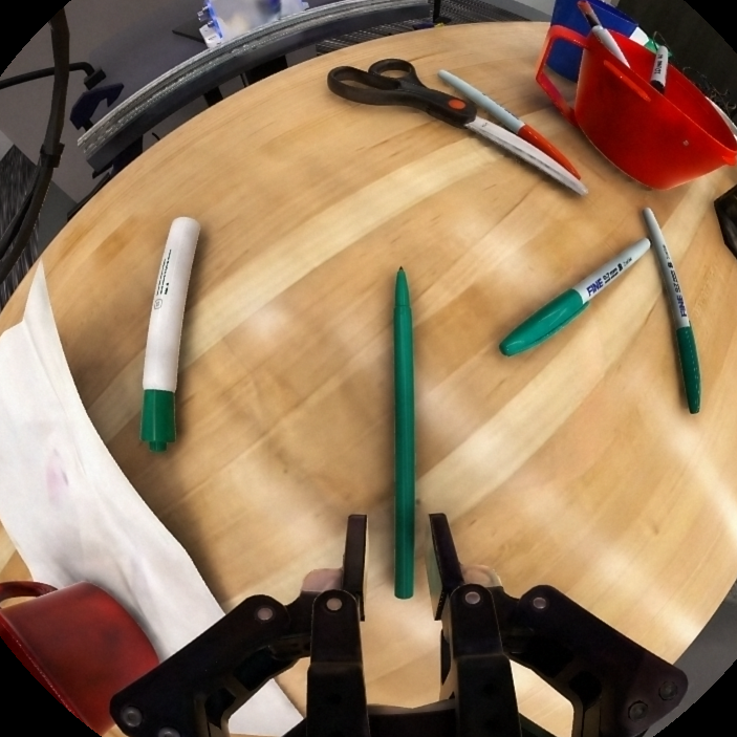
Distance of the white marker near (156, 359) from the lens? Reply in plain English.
Somewhere near 12.6 cm.
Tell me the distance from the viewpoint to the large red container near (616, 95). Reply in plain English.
It's 10.4 cm away.
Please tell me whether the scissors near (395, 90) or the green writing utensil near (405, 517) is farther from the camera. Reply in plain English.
The scissors.
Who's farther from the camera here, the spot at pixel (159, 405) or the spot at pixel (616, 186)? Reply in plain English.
The more distant is the spot at pixel (616, 186).
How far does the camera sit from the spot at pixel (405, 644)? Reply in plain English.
11.5 cm.
